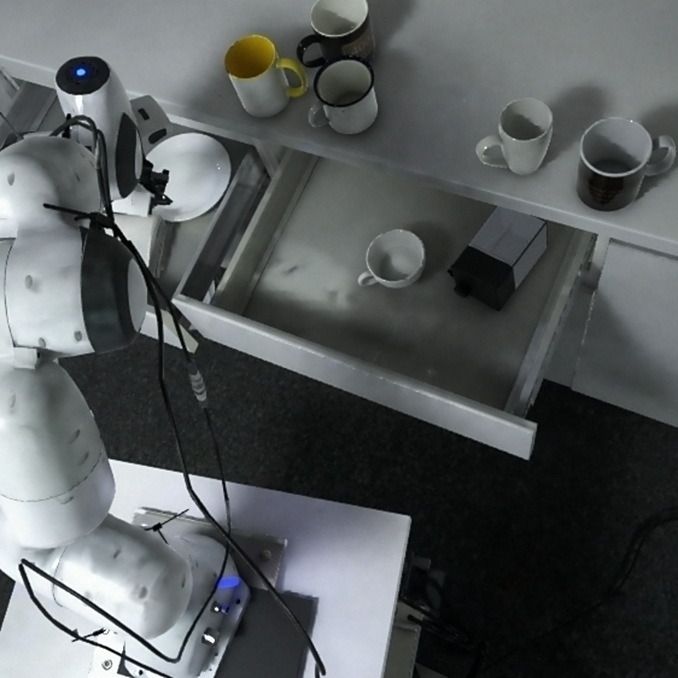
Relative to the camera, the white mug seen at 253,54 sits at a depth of 1.30 meters.
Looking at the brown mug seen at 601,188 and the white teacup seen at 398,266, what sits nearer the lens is the brown mug.
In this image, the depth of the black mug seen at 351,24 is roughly 1.33 meters.
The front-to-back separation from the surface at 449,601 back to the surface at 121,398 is 0.33 meters.
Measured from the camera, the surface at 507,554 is 1.87 meters away.
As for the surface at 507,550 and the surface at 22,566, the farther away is the surface at 507,550.
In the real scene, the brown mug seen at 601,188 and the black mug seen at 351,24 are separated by 0.51 meters, point to point.
